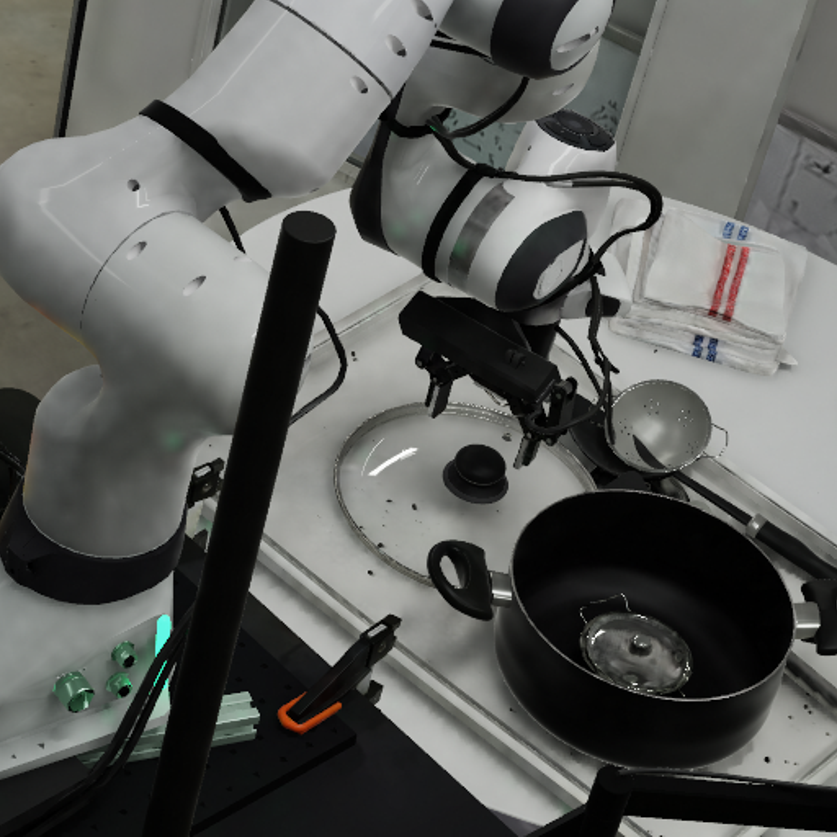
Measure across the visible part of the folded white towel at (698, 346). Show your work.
True size ≈ 17.5 cm
Endpoints: (621, 335), (797, 362)
Size in the image = √((797 − 621)² + (362 − 335)²) = 178 px
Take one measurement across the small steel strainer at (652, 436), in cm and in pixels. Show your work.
True size ≈ 9.6 cm
Endpoints: (622, 460), (701, 399)
Size in the image = √((701 − 622)² + (460 − 399)²) = 100 px
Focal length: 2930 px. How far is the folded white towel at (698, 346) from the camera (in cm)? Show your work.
Depth = focal length × true size / size in the image = 2930 × 17.5 / 178 = 288.1 cm
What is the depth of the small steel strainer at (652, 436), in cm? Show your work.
Depth = focal length × true size / size in the image = 2930 × 9.6 / 100 = 281.3 cm
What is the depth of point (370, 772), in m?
2.131
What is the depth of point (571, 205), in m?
2.336
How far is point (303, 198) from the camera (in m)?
3.760
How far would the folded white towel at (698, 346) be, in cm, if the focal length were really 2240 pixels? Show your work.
Depth = focal length × true size / size in the image = 2240 × 17.5 / 178 = 220.2 cm
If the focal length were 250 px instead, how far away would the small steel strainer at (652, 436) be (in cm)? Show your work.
Depth = focal length × true size / size in the image = 250 × 9.6 / 100 = 24.0 cm
